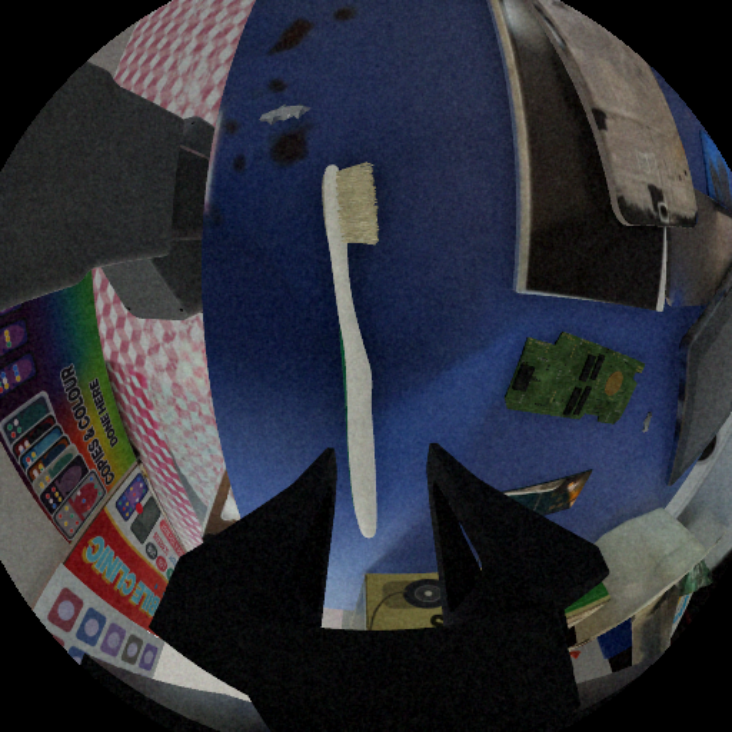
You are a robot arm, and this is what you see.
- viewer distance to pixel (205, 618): 2.8 centimeters.
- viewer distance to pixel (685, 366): 9.6 centimeters.
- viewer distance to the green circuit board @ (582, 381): 11.4 centimeters.
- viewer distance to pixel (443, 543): 8.0 centimeters.
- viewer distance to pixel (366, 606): 15.6 centimeters.
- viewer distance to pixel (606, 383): 11.5 centimeters.
